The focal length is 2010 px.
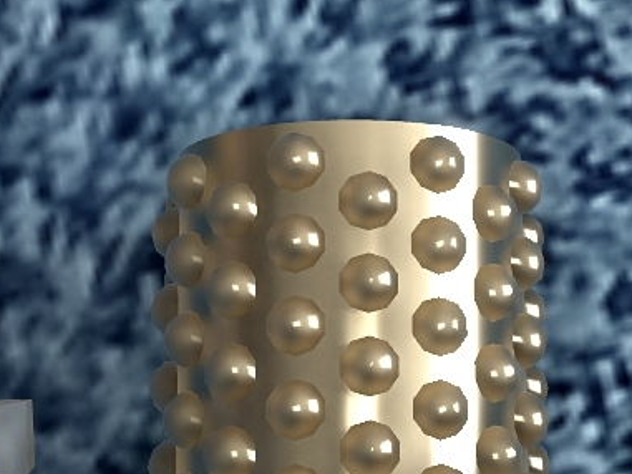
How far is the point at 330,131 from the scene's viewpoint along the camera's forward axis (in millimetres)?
122

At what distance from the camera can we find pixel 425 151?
121 mm

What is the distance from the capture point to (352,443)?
4.61 inches

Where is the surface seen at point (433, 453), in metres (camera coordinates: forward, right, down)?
(0.119, 0.007, 0.013)

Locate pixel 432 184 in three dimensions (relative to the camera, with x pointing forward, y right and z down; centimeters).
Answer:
(12.2, 0.7, -0.3)

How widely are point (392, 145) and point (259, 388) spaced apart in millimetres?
17

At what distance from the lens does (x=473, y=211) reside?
4.86 inches

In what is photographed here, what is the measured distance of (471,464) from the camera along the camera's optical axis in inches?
4.74

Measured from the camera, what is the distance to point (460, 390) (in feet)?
0.39

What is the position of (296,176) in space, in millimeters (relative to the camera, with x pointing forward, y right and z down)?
(121, -1, -4)

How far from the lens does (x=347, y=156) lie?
0.399 ft

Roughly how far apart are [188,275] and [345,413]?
0.046 feet

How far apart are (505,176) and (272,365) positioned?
0.78 inches

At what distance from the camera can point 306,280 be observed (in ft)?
0.40

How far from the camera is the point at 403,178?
4.79 inches

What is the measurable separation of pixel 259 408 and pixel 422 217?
15 millimetres
